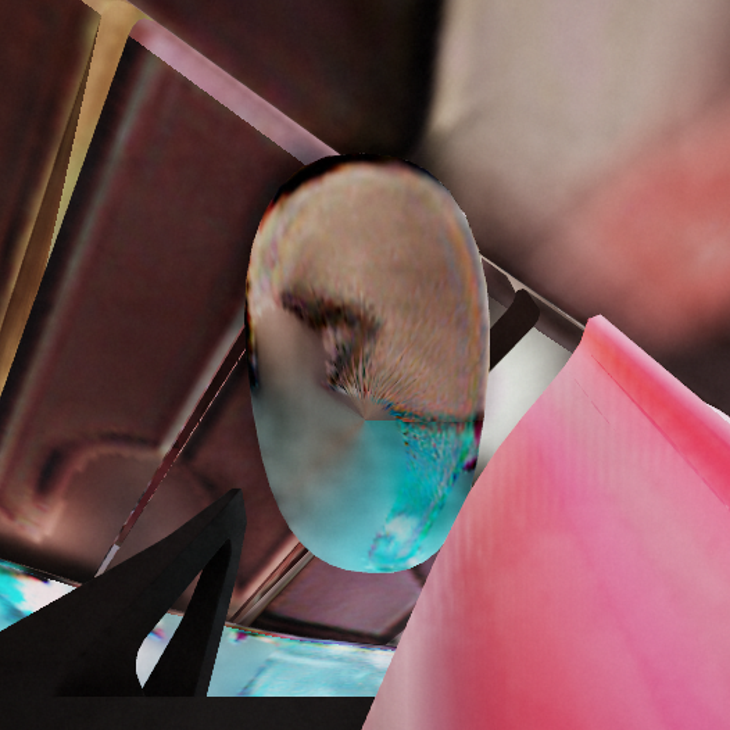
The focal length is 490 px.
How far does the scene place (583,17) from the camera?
91mm

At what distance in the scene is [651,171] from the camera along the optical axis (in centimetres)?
10.3

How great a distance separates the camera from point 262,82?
0.335 ft

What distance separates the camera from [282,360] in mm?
127

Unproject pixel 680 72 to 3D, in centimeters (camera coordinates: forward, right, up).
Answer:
(9.4, 6.2, 5.8)

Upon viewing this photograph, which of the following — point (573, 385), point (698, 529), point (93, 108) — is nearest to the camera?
point (698, 529)

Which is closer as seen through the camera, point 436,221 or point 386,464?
point 436,221

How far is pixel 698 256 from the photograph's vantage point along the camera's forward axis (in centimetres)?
11.3

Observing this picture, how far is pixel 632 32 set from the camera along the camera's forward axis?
9.1 cm

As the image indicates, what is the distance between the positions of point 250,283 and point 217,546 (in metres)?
0.068

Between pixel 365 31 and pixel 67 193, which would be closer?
pixel 365 31

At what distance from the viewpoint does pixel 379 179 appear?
10.3 centimetres

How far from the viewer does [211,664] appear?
0.423 ft

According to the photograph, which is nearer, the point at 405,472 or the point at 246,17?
the point at 246,17

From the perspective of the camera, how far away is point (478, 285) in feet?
0.373

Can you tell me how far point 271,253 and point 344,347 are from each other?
1.13 inches

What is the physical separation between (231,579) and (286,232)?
9.7 cm

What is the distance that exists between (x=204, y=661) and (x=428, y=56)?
14.7 cm

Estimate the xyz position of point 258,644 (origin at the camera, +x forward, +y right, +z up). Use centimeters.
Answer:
(19.2, -4.0, -10.6)

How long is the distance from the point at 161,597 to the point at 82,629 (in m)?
0.019

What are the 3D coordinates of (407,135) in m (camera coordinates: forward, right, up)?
(0.103, 0.009, 0.049)

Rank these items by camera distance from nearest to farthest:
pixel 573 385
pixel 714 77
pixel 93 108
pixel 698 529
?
pixel 698 529
pixel 573 385
pixel 714 77
pixel 93 108
